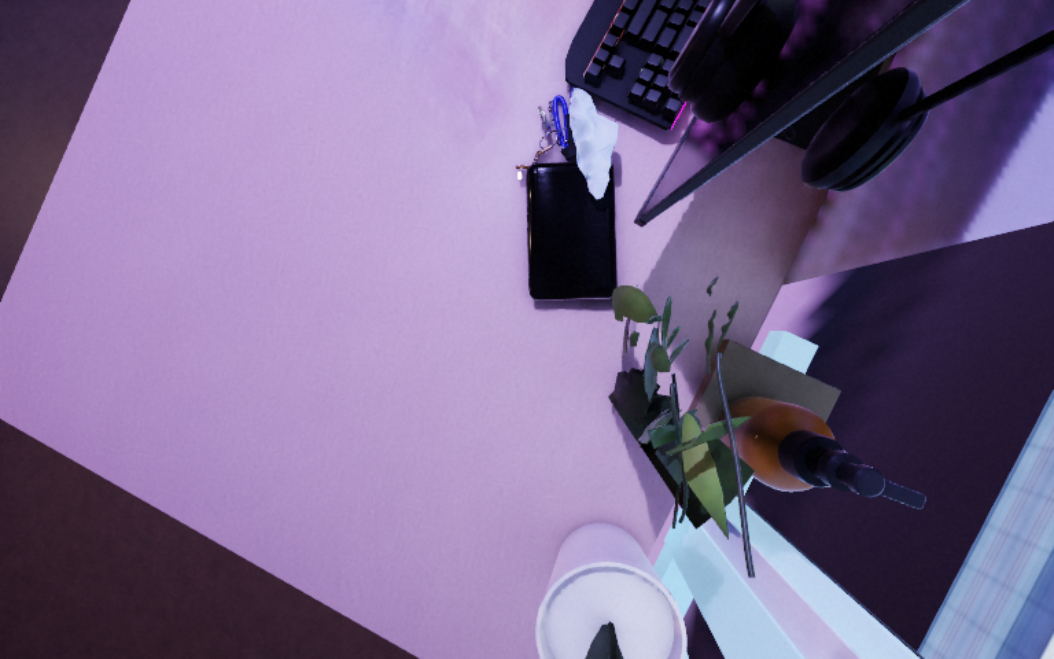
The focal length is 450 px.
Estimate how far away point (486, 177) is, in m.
0.570
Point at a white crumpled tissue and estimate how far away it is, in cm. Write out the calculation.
Location: (585, 131)
Endpoints: (594, 103), (594, 196)
Apparent size = 196 - 103 = 93 px
Real size ≈ 11.1 cm
Depth = focal length * real size / apparent size = 450 * 11.1 / 93 = 53.7 cm
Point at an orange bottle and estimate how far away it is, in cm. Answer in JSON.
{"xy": [796, 437], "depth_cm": 38.9}
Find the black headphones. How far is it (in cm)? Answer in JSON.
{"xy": [891, 113], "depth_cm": 23.2}
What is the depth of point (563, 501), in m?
0.555
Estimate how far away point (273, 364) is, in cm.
59.5
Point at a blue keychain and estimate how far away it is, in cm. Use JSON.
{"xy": [568, 154], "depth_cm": 53.4}
